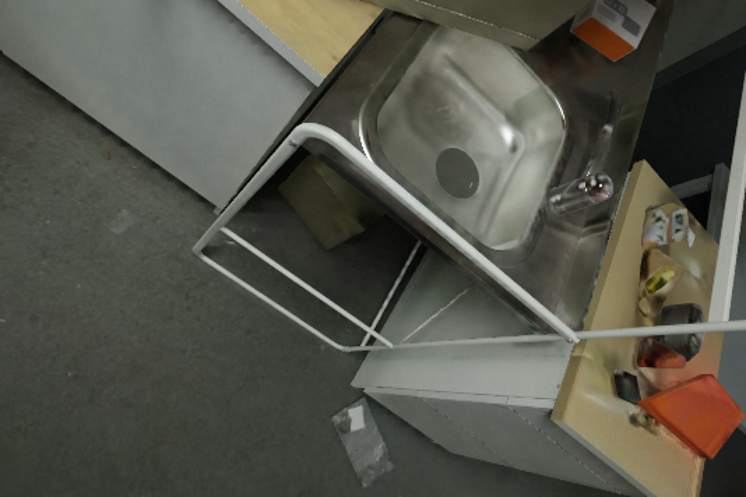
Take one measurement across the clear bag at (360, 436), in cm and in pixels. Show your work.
Physical size ≈ 24.0 cm
Endpoints: (347, 406), (378, 475)
Size in pixels = √((378 - 347)² + (475 - 406)²) = 76 px
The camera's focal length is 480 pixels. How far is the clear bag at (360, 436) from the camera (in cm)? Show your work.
Distance from the camera = focal length × physical size / size in pixels = 480 × 24.0 / 76 = 151.6 cm
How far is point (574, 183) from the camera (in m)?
0.874
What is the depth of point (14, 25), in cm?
102.5
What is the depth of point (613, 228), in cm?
104.5
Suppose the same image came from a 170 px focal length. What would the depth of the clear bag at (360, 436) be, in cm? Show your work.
Distance from the camera = focal length × physical size / size in pixels = 170 × 24.0 / 76 = 53.7 cm
